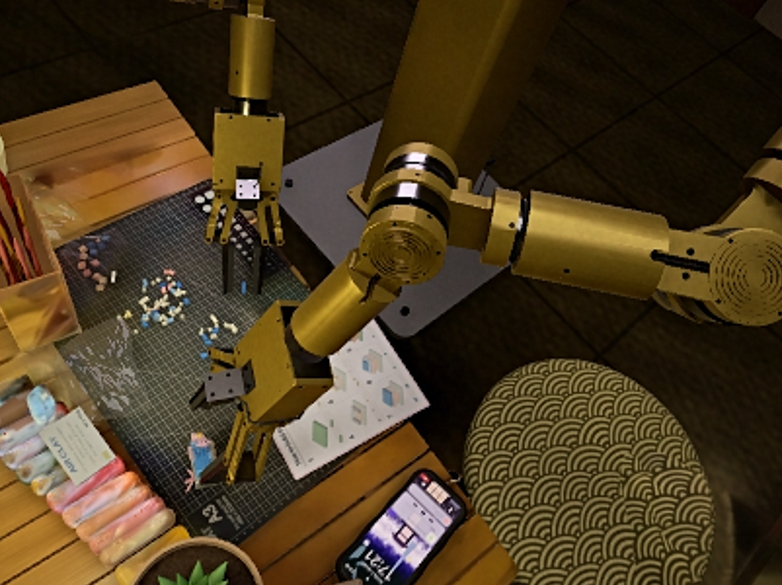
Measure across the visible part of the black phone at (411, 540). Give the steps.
Actual size ≈ 7.8 cm
Endpoints: (380, 512), (432, 559)
Apparent size = √((432 - 380)² + (559 - 512)²) = 70 px
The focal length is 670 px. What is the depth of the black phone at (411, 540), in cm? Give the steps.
Distance from the camera = focal length · actual size / apparent size = 670 · 7.8 / 70 = 74.7 cm
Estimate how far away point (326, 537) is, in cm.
76.7
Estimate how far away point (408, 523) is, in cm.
77.8
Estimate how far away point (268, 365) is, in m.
0.589
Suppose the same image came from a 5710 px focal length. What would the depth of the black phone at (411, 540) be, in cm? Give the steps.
Distance from the camera = focal length · actual size / apparent size = 5710 · 7.8 / 70 = 636.3 cm
